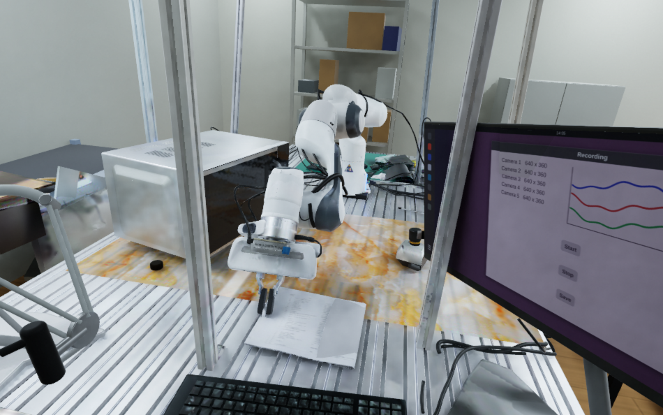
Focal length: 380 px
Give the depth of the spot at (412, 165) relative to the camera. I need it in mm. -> About 2216 mm.
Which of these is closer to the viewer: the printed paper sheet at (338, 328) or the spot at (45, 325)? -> The spot at (45, 325).
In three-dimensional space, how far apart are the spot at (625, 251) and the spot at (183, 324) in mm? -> About 762 mm.
